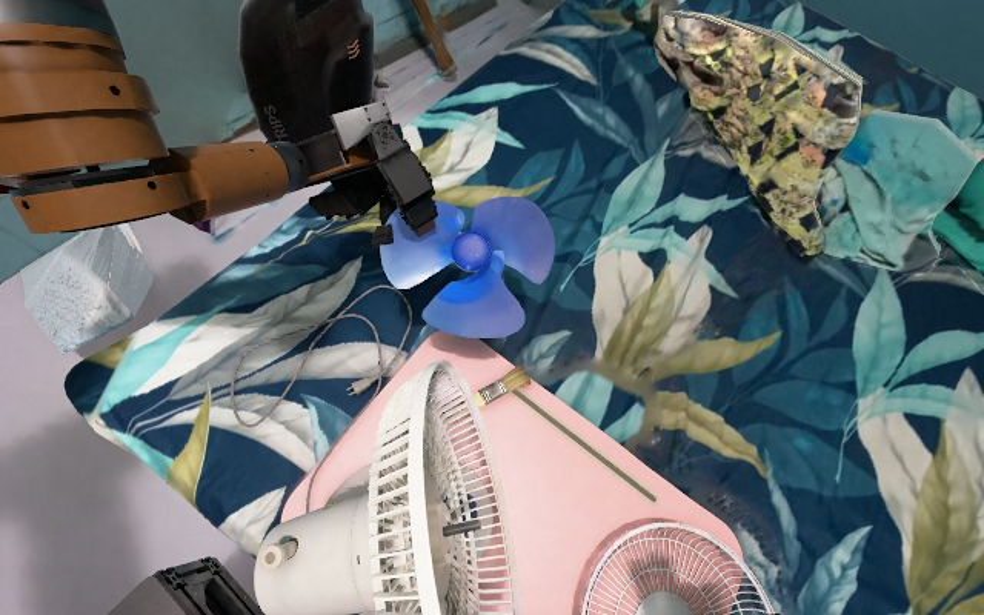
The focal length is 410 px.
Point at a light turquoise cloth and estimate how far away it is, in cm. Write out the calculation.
Position in the image: (884, 177)
Opposite edges: (869, 264), (916, 115)
Size in the image = √((916 − 869)² + (264 − 115)²) = 156 px
Physical size ≈ 35.5 cm
Distance = focal length × physical size / size in the image = 410 × 35.5 / 156 = 93.3 cm
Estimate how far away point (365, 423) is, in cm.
61.8
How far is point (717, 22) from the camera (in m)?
1.038
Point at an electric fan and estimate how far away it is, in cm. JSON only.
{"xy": [423, 529], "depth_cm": 22.4}
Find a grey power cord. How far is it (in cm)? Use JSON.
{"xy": [363, 383], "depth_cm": 63.4}
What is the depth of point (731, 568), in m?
0.604
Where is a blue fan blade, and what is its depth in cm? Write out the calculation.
Position in the image: (489, 303)
Opposite edges: (383, 267), (550, 267)
Size in the image = 550 − 383 = 167 px
Physical size ≈ 20.7 cm
Distance = focal length × physical size / size in the image = 410 × 20.7 / 167 = 50.8 cm
